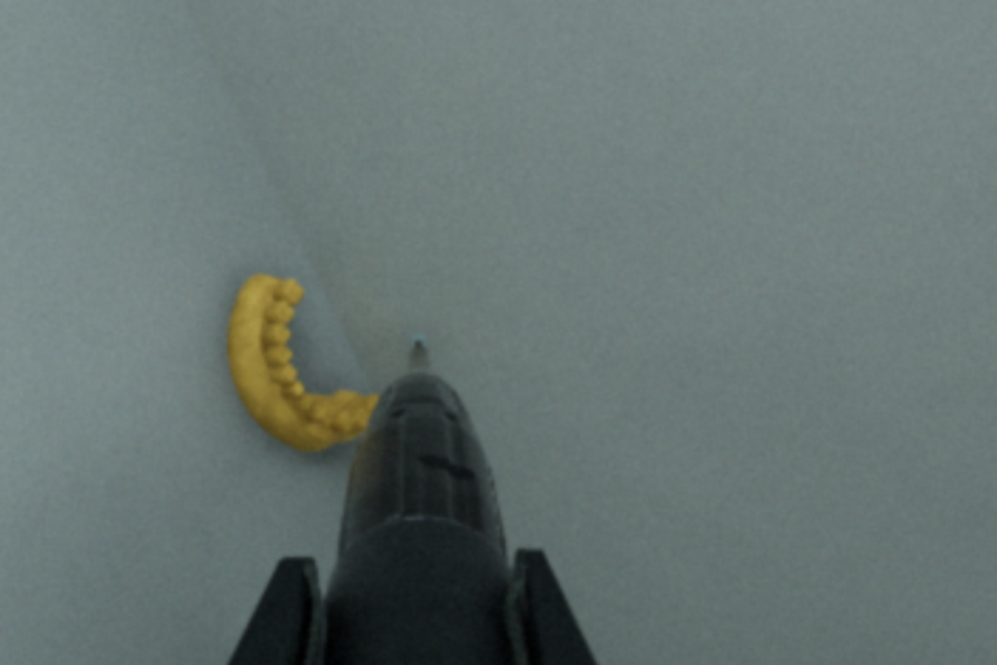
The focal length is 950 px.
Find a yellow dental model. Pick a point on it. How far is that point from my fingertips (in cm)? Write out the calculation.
Where the fingertips would meet: at (420, 598), depth ≈ 12.1 cm
Yellow dental model: at (262, 353), depth ≈ 28.3 cm
Ahead = object depth - fingertip depth = 28.3 - 12.1 = 16.2 cm
Right of the fingertips ≈ -4.8 cm
Down from the fingertips ≈ -2.5 cm
Straight-line distance = √(ahead² + right² + down²) = √(16.2² + (-4.8)² + (-2.5)²) = 17.1 cm
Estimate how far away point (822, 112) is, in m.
0.212
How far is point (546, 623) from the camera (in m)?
0.104
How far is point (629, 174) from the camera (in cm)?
24.4
